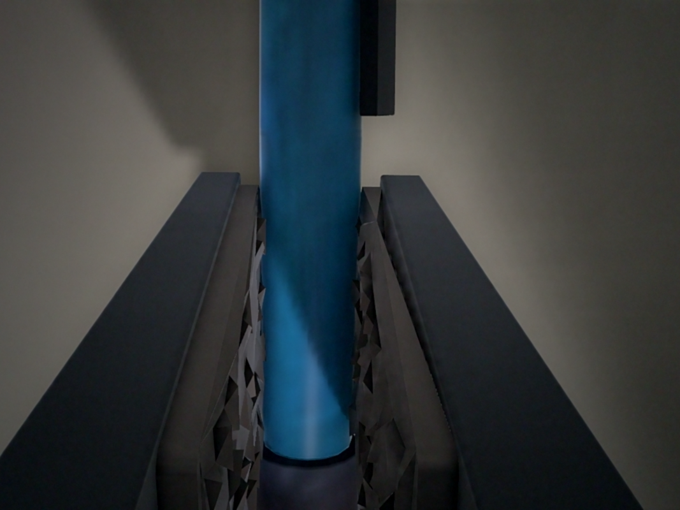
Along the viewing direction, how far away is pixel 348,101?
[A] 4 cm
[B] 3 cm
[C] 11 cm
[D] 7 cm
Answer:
D
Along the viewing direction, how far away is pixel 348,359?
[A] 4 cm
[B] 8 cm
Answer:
B
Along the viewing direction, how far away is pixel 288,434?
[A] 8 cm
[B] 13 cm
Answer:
A
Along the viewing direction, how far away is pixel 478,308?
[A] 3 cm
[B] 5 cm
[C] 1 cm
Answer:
B
